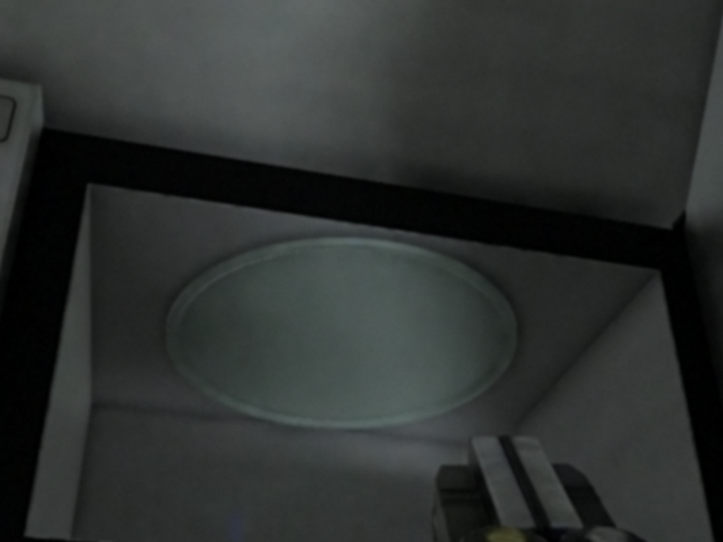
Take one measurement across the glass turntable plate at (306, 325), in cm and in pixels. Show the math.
True size ≈ 20.6 cm
Opposite edges: (165, 333), (516, 333)
Apparent size = 516 - 165 = 351 px
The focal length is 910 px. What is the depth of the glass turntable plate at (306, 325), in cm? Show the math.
Depth = focal length * true size / apparent size = 910 * 20.6 / 351 = 53.4 cm
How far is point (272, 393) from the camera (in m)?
0.61
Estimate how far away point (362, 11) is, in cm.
40.7
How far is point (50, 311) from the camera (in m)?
0.40
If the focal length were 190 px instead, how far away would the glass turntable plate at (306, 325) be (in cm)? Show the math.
Depth = focal length * true size / apparent size = 190 * 20.6 / 351 = 11.2 cm
